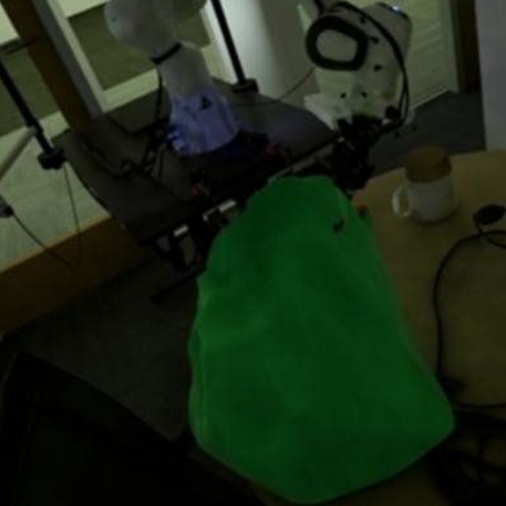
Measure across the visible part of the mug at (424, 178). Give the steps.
Physical size ≈ 13.6 cm
Edges: (424, 147), (424, 220)
Apparent size = 220 - 147 = 73 px
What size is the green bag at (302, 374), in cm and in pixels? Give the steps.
Physical size ≈ 34.5 cm
Edges: (237, 217), (351, 491)
Apparent size = sqrt((351 - 237)^2 + (491 - 217)^2) = 297 px
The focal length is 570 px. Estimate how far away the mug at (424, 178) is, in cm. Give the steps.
Distance from the camera = focal length * physical size / apparent size = 570 * 13.6 / 73 = 106.2 cm
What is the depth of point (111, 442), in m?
0.80
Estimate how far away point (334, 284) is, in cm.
58.6
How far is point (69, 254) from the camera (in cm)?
249.6
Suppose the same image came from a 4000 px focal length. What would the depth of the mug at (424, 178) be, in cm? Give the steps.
Distance from the camera = focal length * physical size / apparent size = 4000 * 13.6 / 73 = 745.2 cm
